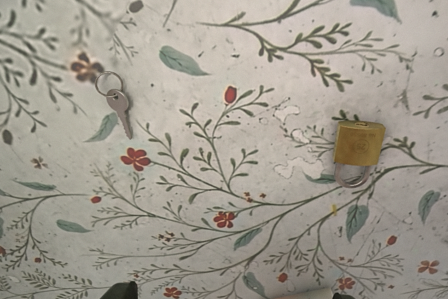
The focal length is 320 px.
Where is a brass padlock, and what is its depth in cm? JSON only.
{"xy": [360, 134], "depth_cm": 17.5}
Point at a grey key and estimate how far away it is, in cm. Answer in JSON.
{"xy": [118, 104], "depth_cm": 19.0}
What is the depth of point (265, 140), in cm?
19.6
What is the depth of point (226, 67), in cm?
18.0
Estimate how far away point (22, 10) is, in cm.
17.8
